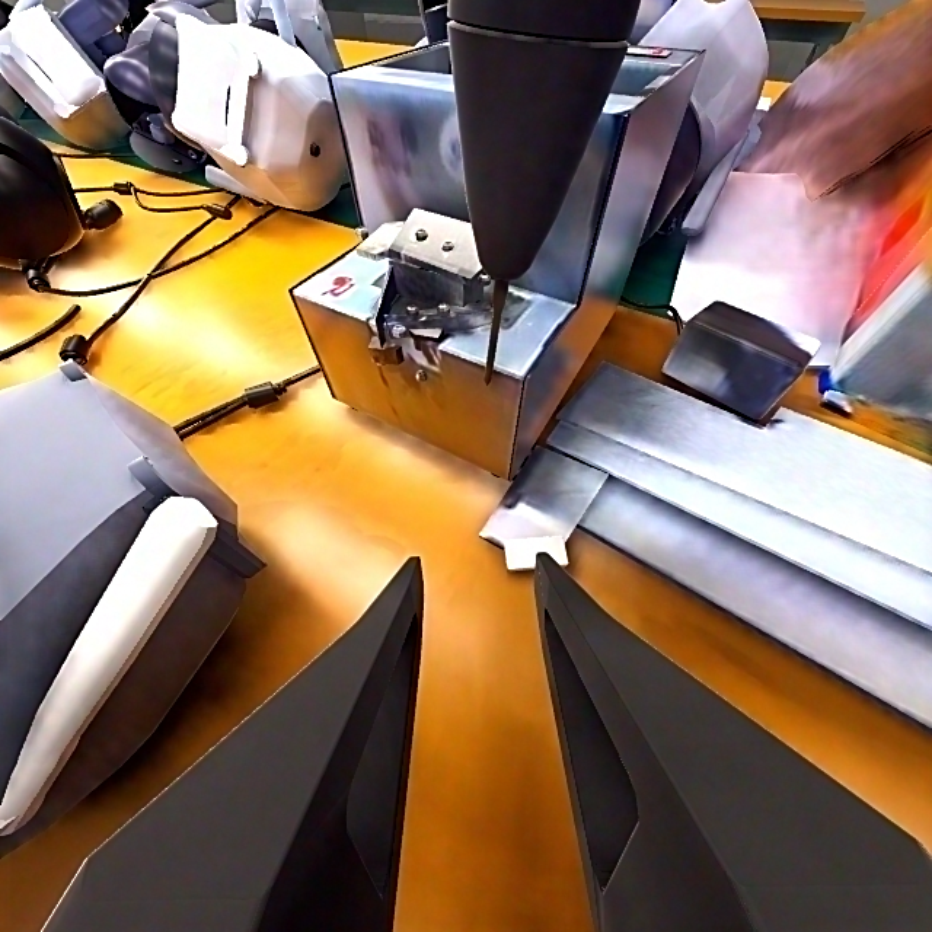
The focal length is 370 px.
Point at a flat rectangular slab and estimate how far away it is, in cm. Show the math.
Position in the image: (533, 507)
Opposite edges: (511, 484), (574, 525)
Span in pixels = √((574 - 511)² + (525 - 484)²) = 75 px
Physical span ≈ 3.8 cm
Depth = focal length · physical span / span in pixels = 370 · 3.8 / 75 = 18.7 cm
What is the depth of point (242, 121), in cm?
30.5
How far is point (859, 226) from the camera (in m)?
0.283
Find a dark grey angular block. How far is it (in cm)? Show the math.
Position in the image: (734, 341)
Opposite edges: (718, 400), (761, 317)
Span in pixels = √((761 - 718)² + (400 - 317)²) = 93 px
Physical span ≈ 5.5 cm
Depth = focal length · physical span / span in pixels = 370 · 5.5 / 93 = 21.9 cm
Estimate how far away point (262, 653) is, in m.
0.160
